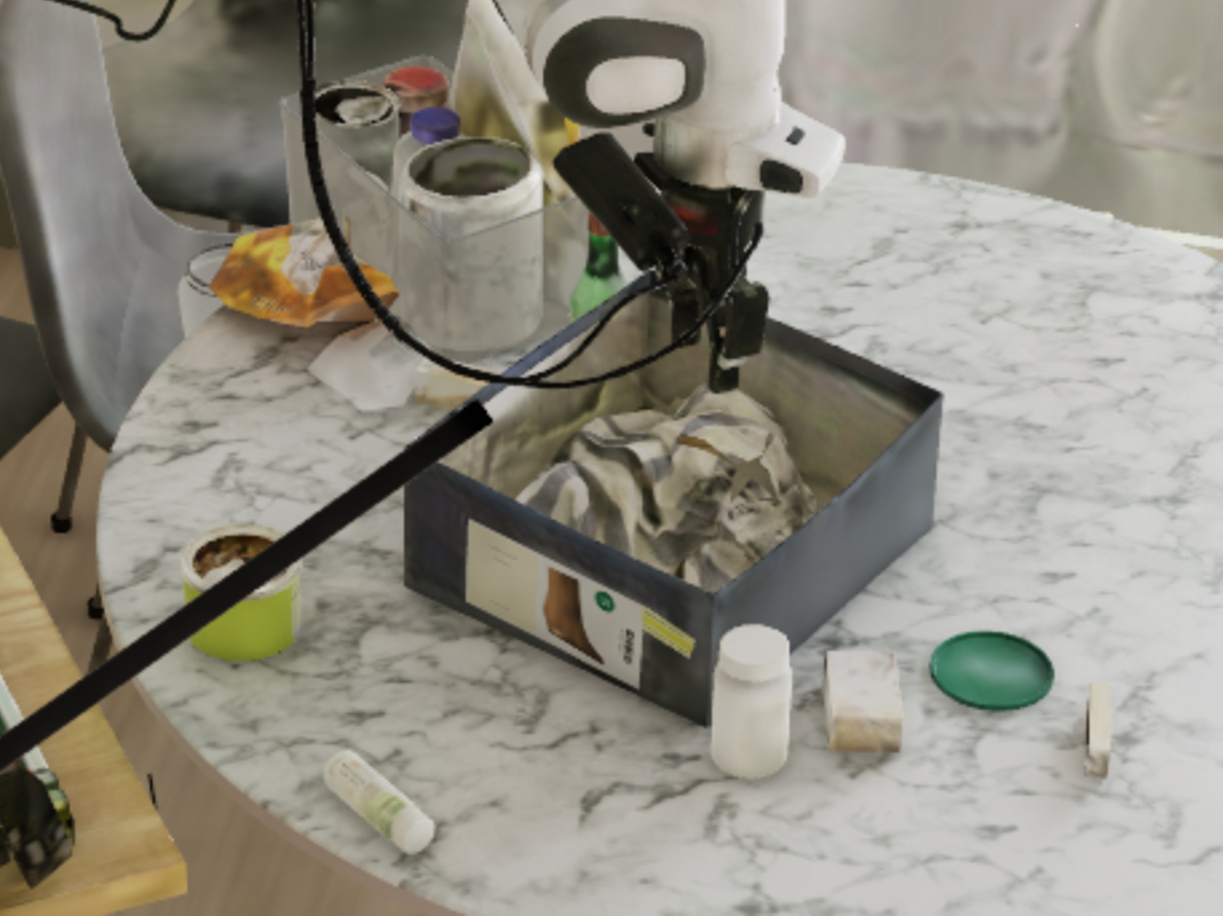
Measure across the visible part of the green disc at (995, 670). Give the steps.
Physical span ≈ 9.0 cm
Opposite edges: (928, 670), (1054, 670)
Span in pixels = 1054 - 928 = 126 px
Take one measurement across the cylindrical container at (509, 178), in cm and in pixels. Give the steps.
Physical span ≈ 11.1 cm
Opposite edges: (404, 204), (536, 160)
Span in pixels = √((536 - 404)² + (204 - 160)²) = 139 px
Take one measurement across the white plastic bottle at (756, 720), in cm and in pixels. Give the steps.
Physical span ≈ 5.2 cm
Opposite edges: (712, 719), (789, 722)
Span in pixels = √((789 - 712)² + (722 - 719)²) = 77 px
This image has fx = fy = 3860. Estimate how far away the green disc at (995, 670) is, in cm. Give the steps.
Distance = focal length × physical span / span in pixels = 3860 × 9.0 / 126 = 275.7 cm
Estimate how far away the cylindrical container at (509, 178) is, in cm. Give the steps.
Distance = focal length × physical span / span in pixels = 3860 × 11.1 / 139 = 308.2 cm
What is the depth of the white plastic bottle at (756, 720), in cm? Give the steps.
Distance = focal length × physical span / span in pixels = 3860 × 5.2 / 77 = 260.7 cm
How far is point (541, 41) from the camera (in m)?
2.62
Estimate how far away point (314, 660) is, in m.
2.73
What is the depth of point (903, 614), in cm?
279.5
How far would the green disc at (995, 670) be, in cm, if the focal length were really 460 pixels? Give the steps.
Distance = focal length × physical span / span in pixels = 460 × 9.0 / 126 = 32.9 cm
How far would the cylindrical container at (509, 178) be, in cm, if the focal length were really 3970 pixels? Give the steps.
Distance = focal length × physical span / span in pixels = 3970 × 11.1 / 139 = 317.0 cm
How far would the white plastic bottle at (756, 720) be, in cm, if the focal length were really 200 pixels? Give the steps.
Distance = focal length × physical span / span in pixels = 200 × 5.2 / 77 = 13.5 cm
